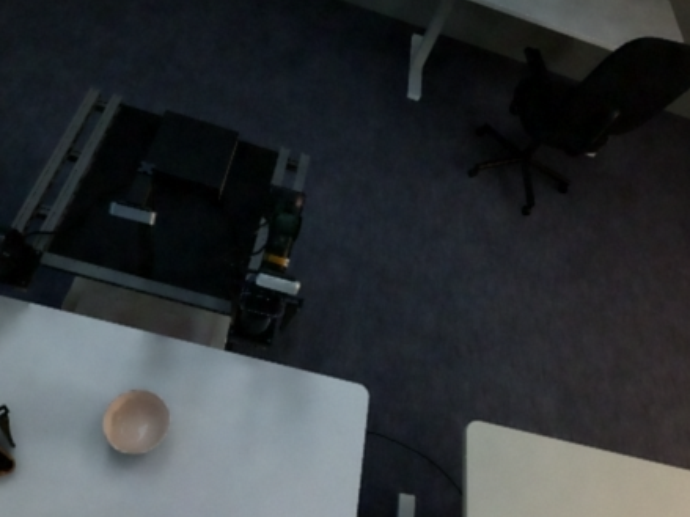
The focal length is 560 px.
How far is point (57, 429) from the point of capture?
1235 mm

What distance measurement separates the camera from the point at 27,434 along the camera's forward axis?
1212 millimetres

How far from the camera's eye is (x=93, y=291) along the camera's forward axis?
1718 mm

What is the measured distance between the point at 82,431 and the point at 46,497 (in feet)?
0.50

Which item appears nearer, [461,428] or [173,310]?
[173,310]

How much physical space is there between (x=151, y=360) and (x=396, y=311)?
55.87 inches

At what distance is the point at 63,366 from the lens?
51.69 inches

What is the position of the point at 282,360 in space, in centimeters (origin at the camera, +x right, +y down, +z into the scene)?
(-26.4, 42.6, 230.2)

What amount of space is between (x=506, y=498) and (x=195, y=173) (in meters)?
1.24

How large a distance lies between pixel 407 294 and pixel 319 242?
0.49m

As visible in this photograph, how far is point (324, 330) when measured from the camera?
95.96 inches

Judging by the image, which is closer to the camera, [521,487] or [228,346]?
[521,487]

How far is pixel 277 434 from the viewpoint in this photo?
138.3cm

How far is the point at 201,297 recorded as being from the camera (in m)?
1.46

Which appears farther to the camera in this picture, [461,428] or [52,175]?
[461,428]

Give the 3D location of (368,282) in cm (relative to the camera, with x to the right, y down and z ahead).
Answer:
(10.7, 11.4, 264.7)

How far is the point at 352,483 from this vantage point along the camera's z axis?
1.38 m
